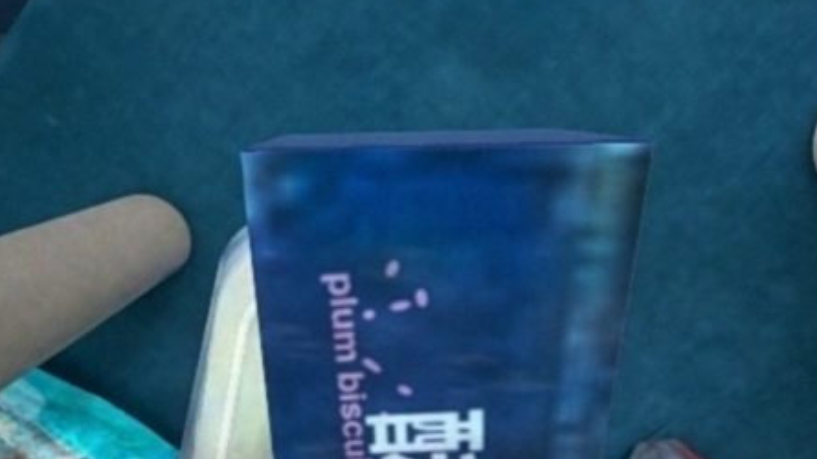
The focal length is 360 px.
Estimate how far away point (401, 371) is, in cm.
6.0
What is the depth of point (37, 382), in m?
0.227
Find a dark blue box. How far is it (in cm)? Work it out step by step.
Position in the image: (402, 351)
Edges: (271, 450), (604, 450)
Size in the image = 604 - 271 = 333 px
Actual size ≈ 5.8 cm
Depth = focal length · actual size / size in the image = 360 · 5.8 / 333 = 6.3 cm
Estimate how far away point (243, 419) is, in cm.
15.7
